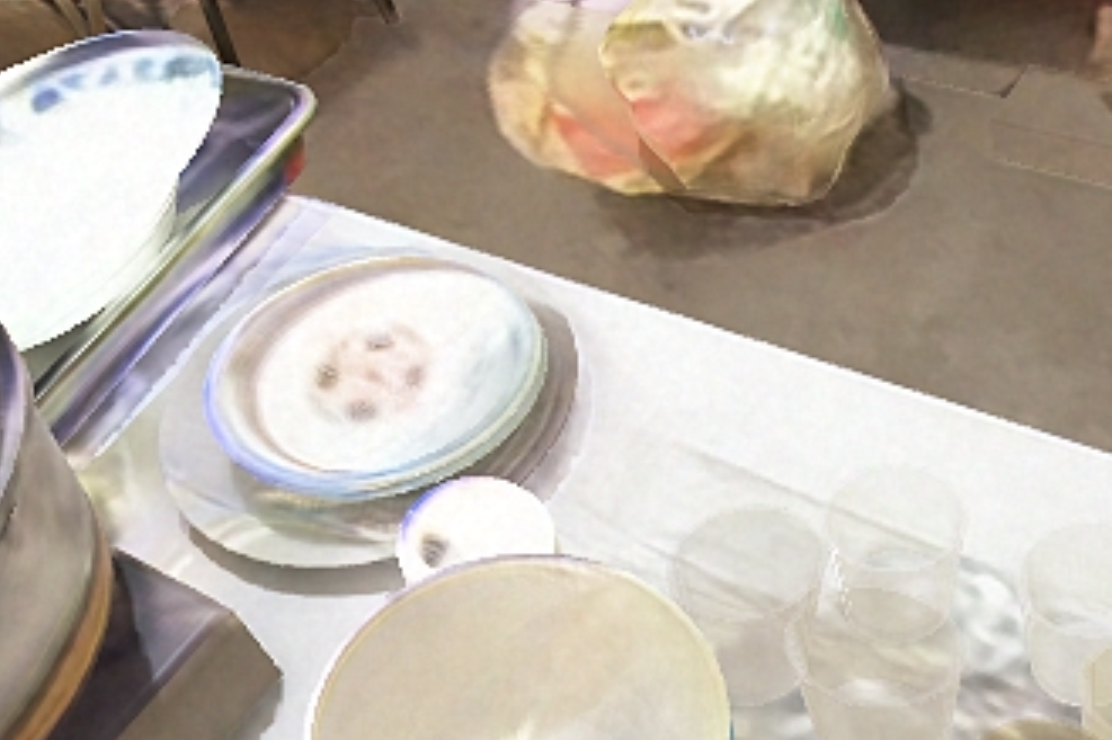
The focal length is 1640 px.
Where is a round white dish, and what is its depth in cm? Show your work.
Location: (427, 366)
Endpoints: (210, 427), (533, 320)
Apparent size = sqrt((533 - 210)**2 + (427 - 320)**2) = 340 px
Actual size ~ 18.3 cm
Depth = focal length * actual size / apparent size = 1640 * 18.3 / 340 = 88.3 cm
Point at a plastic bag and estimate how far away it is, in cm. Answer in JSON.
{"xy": [738, 82], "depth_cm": 188.9}
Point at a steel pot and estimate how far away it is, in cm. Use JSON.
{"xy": [18, 599], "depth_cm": 68.6}
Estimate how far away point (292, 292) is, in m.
0.940
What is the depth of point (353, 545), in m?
0.838
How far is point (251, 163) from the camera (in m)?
1.033
